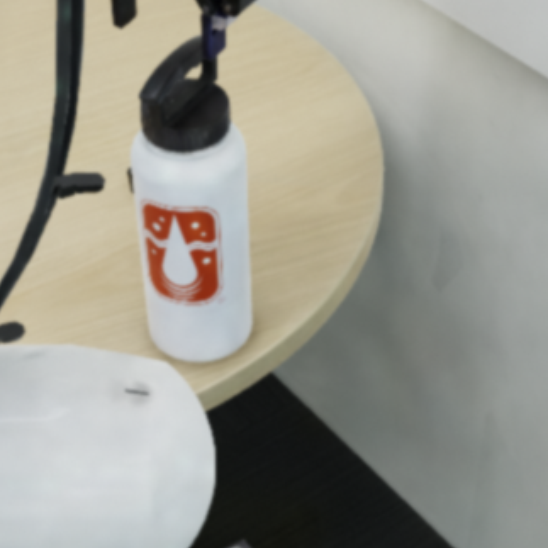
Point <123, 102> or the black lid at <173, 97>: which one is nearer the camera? The black lid at <173, 97>.
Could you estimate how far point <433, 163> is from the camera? 1.53 m.
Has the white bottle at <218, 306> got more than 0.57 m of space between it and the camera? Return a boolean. True
